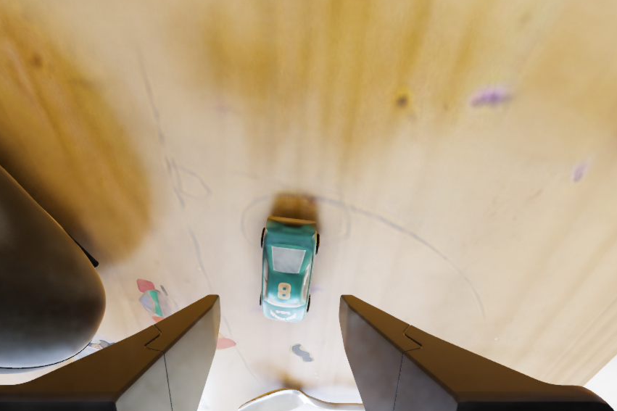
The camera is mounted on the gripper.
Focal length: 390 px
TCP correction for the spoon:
left by 14 millimetres, down by 150 millimetres
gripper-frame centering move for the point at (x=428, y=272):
right by 70 millimetres, down by 11 millimetres
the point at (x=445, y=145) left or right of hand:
right
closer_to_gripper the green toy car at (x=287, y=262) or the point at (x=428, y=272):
the green toy car at (x=287, y=262)
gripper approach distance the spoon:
86 millimetres
